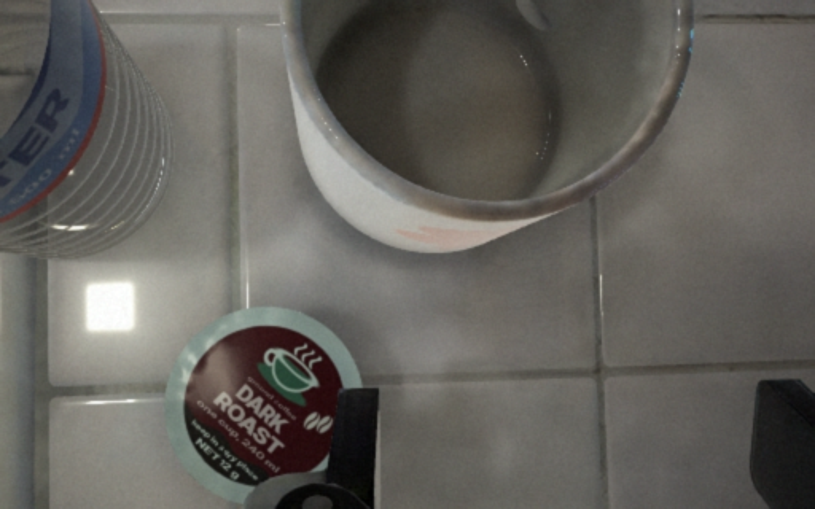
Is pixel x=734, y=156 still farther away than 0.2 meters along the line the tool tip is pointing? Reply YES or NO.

NO

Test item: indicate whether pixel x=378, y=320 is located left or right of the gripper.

left

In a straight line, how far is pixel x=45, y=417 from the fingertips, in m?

0.161 meters

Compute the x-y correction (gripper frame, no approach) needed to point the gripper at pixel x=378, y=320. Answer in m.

left by 0.036 meters, down by 0.015 meters

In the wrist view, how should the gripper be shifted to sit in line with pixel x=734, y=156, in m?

right by 0.079 meters, up by 0.032 meters

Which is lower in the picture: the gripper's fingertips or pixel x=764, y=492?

pixel x=764, y=492

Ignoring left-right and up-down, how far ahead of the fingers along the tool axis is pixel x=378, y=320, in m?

0.096 meters

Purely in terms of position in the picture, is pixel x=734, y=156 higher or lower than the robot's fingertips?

higher

